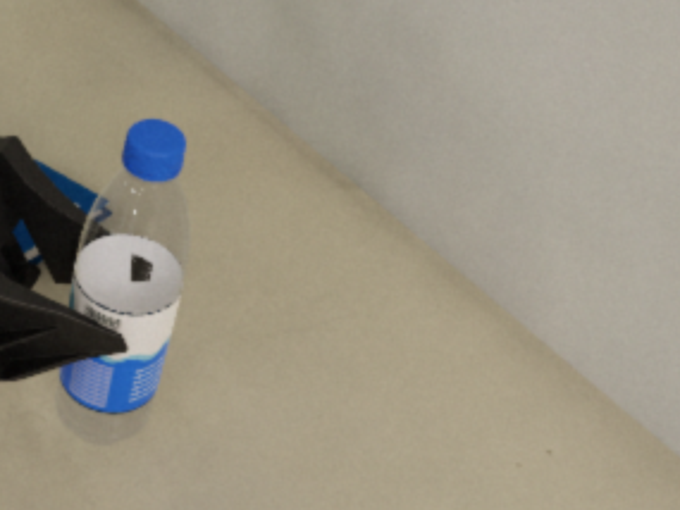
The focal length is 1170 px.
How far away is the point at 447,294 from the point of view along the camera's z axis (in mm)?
815

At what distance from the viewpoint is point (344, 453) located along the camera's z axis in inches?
27.99

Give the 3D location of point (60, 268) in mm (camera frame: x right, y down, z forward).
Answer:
(-172, 8, 707)

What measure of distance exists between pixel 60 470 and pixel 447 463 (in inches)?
9.24

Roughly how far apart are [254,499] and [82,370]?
0.126 m

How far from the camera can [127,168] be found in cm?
58.6

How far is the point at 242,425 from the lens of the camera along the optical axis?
733 mm

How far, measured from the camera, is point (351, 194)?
2.985 feet

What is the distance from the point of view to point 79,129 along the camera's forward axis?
1.009 m

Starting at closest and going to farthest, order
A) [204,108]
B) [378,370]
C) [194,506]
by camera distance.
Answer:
[194,506]
[378,370]
[204,108]

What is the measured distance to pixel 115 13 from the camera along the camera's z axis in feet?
3.848

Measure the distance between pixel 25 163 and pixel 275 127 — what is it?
34.5cm

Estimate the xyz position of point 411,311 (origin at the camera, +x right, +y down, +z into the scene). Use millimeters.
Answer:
(47, 38, 805)

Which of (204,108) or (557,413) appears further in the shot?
(204,108)

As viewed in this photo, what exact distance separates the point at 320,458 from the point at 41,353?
180 millimetres

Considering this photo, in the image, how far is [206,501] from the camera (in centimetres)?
68.8

